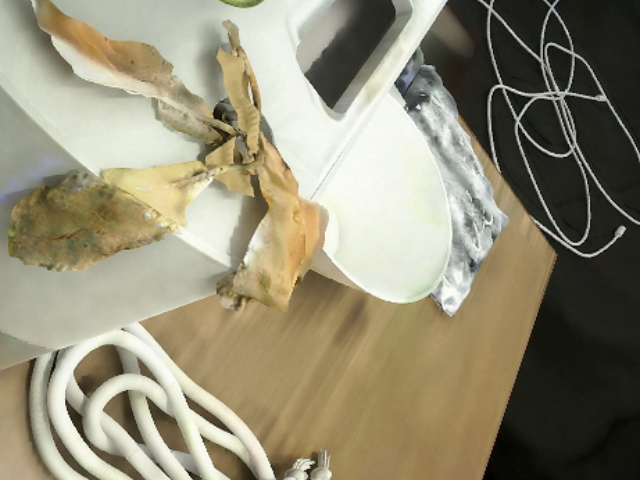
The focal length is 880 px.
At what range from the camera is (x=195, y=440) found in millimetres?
347

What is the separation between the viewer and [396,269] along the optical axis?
457 millimetres

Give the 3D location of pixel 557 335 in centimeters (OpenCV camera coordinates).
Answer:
(28.5, 11.5, 106.5)

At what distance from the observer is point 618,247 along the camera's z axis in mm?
1289

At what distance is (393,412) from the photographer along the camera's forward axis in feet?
1.548

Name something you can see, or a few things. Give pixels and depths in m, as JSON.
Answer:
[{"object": "white rope", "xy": [177, 384], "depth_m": 0.347}, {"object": "white cable", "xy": [543, 96], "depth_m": 1.258}, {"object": "withered plant", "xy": [56, 243], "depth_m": 0.206}]

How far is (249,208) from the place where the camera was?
22.6 cm

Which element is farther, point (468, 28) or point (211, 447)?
point (468, 28)

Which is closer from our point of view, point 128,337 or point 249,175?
point 249,175

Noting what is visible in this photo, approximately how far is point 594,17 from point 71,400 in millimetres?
1416

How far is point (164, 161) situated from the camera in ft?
0.688

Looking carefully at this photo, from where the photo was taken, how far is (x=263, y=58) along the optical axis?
0.251m

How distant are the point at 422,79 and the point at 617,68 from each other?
105.8 cm

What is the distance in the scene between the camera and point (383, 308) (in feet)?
1.629

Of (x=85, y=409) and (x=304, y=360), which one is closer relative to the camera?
(x=85, y=409)

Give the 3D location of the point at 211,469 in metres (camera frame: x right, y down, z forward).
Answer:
(-0.044, 0.092, 0.349)

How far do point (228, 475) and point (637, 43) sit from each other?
4.964 ft

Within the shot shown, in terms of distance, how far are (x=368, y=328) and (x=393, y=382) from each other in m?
0.033
